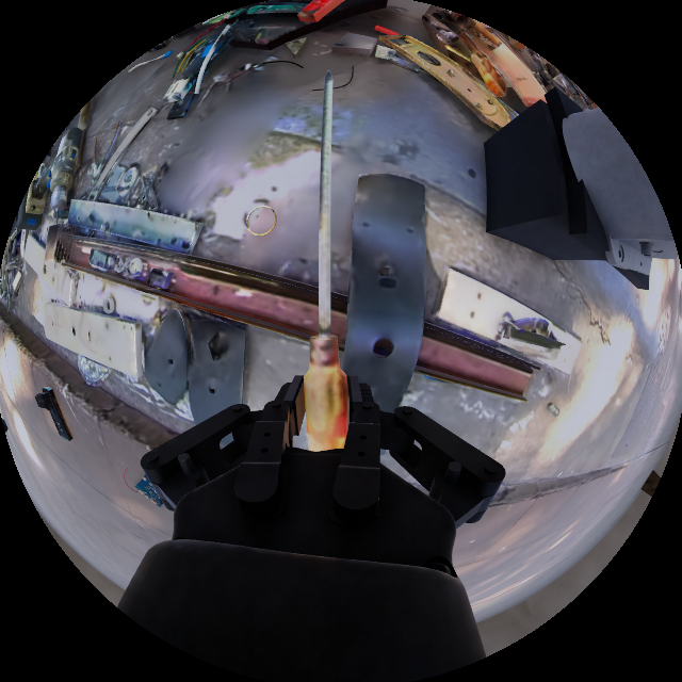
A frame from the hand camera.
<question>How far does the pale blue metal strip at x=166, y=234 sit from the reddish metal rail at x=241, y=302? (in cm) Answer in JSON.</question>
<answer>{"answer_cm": 13.7}</answer>
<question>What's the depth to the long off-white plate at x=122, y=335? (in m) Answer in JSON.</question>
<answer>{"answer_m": 0.245}</answer>
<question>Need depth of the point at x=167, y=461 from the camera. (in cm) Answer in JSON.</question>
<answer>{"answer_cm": 6.2}</answer>
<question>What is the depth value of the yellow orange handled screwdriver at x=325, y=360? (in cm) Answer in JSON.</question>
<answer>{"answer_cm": 13.3}</answer>
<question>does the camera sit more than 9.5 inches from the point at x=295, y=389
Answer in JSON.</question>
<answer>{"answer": false}</answer>
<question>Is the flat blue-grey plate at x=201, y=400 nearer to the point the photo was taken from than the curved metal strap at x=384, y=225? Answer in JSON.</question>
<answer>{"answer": false}</answer>
